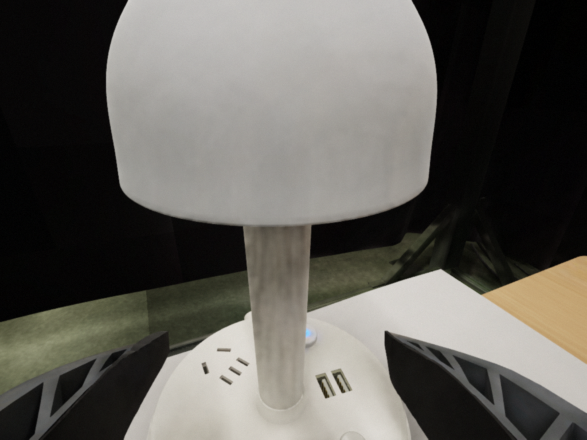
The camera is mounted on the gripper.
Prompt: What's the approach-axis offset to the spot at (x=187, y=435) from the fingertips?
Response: about 12 millimeters

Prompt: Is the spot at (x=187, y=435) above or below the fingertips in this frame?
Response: below

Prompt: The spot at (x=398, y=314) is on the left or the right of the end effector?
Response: right

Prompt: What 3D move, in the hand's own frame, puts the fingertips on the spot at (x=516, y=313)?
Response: 211 millimeters to the right, then 54 millimeters down, then 145 millimeters forward

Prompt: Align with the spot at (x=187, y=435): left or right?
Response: left

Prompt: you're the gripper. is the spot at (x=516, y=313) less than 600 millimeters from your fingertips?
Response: yes

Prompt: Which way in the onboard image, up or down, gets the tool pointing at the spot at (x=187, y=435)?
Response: down

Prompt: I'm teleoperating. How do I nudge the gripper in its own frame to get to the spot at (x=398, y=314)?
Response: 93 millimeters to the right, then 39 millimeters down, then 118 millimeters forward

